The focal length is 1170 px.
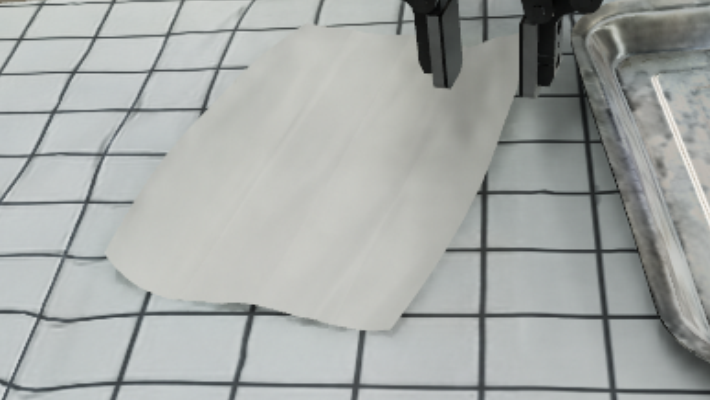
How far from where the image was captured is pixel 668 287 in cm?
45.0

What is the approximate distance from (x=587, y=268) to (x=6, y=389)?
0.242 m

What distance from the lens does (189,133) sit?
560 mm

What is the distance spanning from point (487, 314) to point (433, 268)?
0.114ft

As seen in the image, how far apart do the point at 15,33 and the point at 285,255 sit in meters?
0.281

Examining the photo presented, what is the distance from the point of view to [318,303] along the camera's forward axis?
0.481 metres

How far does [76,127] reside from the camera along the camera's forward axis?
1.984 feet

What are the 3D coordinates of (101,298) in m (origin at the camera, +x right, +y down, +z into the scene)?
(-0.110, 0.043, 0.501)

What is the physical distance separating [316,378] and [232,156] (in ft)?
0.483

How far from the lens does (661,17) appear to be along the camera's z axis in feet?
1.968

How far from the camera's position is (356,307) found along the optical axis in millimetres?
480

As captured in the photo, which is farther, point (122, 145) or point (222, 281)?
point (122, 145)

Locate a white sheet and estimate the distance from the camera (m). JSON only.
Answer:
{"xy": [338, 144], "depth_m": 0.567}

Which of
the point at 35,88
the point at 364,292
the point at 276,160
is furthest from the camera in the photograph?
the point at 35,88

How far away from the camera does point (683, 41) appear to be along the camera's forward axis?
23.61 inches

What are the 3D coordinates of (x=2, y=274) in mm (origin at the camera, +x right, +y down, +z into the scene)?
(-159, 34, 520)

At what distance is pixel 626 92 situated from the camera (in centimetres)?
57.7

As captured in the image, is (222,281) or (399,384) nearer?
(399,384)
